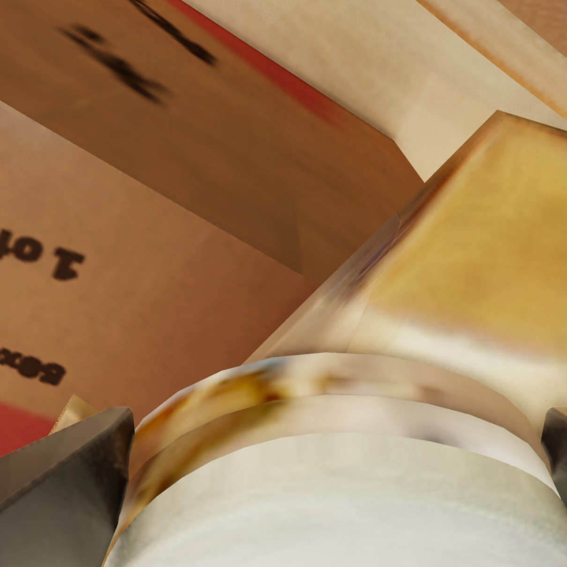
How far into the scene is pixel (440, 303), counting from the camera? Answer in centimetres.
14.1 cm.
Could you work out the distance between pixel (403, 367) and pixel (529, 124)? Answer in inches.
Approximately 2.0 in.
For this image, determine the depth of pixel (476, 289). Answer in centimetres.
Somewhere near 14.0 cm.
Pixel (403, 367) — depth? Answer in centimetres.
That's 12.5 cm.
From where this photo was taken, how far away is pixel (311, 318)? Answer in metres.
Close to 0.142 m.
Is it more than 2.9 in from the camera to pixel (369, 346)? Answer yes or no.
Yes.
